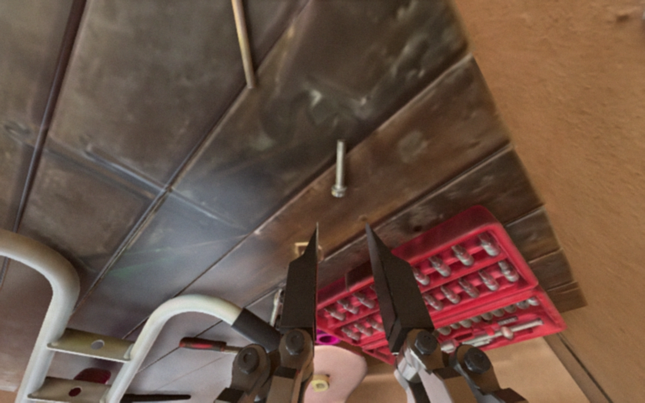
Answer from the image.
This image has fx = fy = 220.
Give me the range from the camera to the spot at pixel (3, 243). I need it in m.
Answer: 0.197 metres
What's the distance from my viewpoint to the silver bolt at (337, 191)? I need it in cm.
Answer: 17.1 centimetres
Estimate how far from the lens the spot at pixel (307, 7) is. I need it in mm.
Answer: 114 millimetres
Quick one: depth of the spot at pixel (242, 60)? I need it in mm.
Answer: 128 millimetres
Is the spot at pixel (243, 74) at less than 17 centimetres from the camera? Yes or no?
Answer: Yes
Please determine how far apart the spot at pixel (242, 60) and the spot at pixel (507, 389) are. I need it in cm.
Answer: 17.4 centimetres
